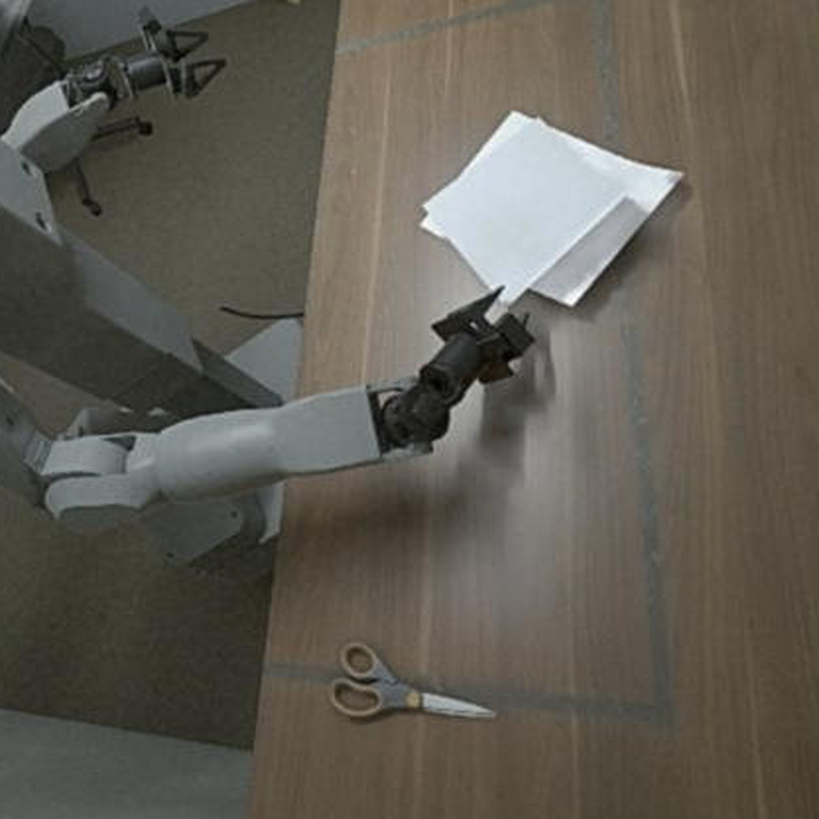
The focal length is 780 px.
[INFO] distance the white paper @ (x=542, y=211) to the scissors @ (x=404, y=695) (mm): 664
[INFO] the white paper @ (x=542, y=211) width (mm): 217
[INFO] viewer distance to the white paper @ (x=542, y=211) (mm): 1102
